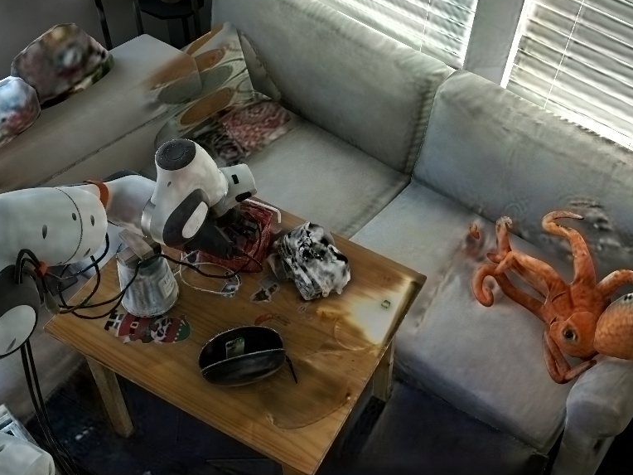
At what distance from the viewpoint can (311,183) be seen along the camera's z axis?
2393mm

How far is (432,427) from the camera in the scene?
1.884 meters

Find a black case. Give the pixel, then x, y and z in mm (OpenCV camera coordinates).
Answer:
(258, 346), at (-112, 213, 1427)

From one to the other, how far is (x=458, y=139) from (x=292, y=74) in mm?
661

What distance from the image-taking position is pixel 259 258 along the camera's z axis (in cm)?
154.4

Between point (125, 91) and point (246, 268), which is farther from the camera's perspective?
point (125, 91)

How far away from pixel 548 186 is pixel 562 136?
0.518 feet

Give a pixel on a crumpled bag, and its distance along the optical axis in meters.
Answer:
(319,266), 1.477 meters

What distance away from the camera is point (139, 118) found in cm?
232.8

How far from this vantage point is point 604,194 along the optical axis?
2.028 meters

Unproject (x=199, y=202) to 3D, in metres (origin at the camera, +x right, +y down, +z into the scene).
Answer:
(-0.198, -0.060, 1.242)

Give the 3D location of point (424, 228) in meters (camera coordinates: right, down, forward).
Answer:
(0.350, -0.029, 2.295)

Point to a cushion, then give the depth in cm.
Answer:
[224, 67], 249.4 cm

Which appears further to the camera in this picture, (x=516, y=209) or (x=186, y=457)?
(x=516, y=209)

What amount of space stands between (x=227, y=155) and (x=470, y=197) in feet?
2.712

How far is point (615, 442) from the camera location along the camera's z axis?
2058mm

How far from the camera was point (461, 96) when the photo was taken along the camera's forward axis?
2193 millimetres

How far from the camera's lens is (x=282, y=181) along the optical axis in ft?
7.846

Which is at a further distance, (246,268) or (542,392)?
(542,392)

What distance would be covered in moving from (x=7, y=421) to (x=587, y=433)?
139.1cm
